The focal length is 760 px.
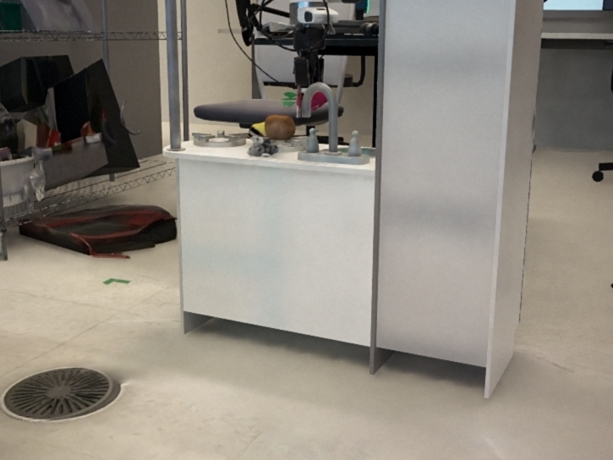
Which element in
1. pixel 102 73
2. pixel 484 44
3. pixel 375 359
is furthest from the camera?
pixel 102 73

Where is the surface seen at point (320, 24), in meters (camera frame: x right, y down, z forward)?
(0.033, -0.470, 1.743)

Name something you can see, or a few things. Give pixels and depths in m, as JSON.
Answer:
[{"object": "tap spout", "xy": [333, 127], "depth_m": 1.627}, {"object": "brown plushy", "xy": [278, 125], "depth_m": 1.782}, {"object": "backpack", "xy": [130, 220], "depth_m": 2.650}, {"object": "small grey plushy", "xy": [259, 148], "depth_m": 1.688}]

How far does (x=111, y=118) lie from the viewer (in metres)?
3.05

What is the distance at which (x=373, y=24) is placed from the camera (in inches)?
82.32

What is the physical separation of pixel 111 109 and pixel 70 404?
1777mm

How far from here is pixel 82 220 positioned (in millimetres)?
2640

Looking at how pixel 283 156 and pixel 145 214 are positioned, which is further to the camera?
pixel 145 214

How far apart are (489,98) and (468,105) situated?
0.136 feet

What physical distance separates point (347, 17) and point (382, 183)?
5.232ft

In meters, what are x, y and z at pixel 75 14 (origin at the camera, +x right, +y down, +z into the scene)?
(-0.809, -0.755, 2.675)

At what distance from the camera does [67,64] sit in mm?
3008

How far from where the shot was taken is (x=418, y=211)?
5.033ft

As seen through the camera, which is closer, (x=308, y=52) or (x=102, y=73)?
(x=308, y=52)

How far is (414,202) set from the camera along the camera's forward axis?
5.029ft

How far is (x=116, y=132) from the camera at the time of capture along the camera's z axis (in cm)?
309.6

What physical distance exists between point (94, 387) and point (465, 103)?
0.94 m

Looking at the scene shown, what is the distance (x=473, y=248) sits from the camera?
4.921 ft
